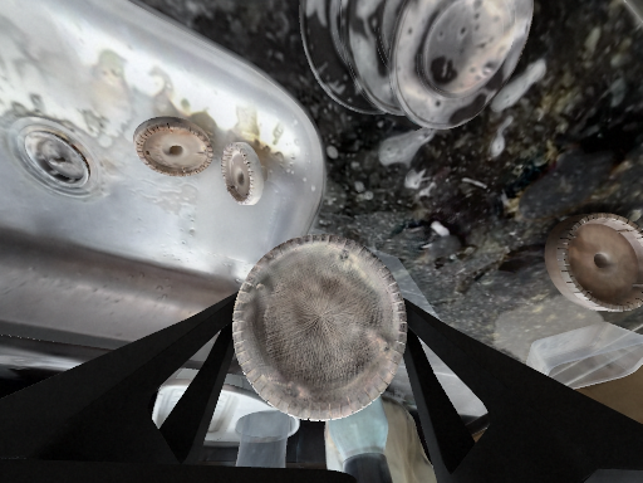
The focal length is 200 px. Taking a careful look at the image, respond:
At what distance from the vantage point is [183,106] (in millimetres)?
222

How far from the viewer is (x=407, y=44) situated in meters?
0.100

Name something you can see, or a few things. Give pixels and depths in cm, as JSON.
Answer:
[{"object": "shiny stacked discs", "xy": [372, 23], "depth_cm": 10.0}, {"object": "brown notched disc", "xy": [614, 258], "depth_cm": 17.0}]

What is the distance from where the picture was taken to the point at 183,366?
271mm

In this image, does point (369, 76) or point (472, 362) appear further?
point (369, 76)

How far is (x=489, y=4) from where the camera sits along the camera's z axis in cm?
9.3

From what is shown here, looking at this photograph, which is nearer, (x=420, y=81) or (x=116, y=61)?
(x=420, y=81)

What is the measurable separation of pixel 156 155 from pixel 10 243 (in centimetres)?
27.8

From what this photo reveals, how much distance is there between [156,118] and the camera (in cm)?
18.9

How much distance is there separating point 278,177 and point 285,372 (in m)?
0.228

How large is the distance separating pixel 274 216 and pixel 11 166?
31.6cm

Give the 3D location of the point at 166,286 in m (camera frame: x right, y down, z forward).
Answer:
(-0.253, 0.073, 0.332)

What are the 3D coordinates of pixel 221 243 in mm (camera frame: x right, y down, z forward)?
(-154, 3, 313)

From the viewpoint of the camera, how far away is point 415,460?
29.4cm

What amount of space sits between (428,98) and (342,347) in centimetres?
13.7

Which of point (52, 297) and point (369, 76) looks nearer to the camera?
point (369, 76)

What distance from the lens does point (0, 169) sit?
24.6cm

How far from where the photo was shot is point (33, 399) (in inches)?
1.57
